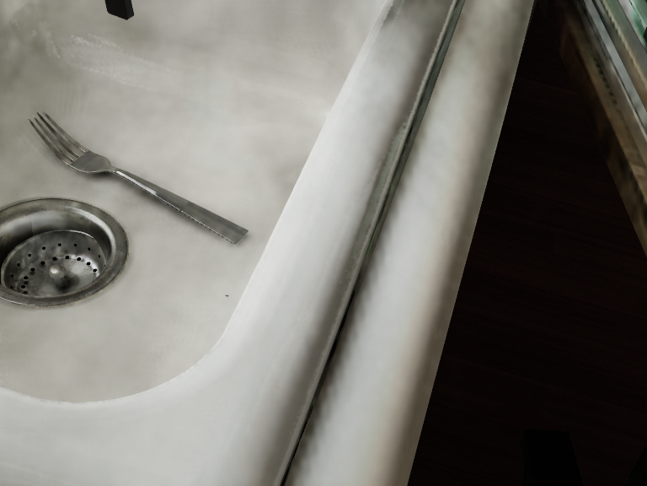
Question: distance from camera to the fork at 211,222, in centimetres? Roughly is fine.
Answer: 76 centimeters

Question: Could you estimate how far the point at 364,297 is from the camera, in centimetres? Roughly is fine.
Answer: 46 centimeters

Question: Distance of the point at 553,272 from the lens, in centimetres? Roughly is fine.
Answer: 189 centimeters

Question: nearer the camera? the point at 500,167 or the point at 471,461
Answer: The point at 471,461

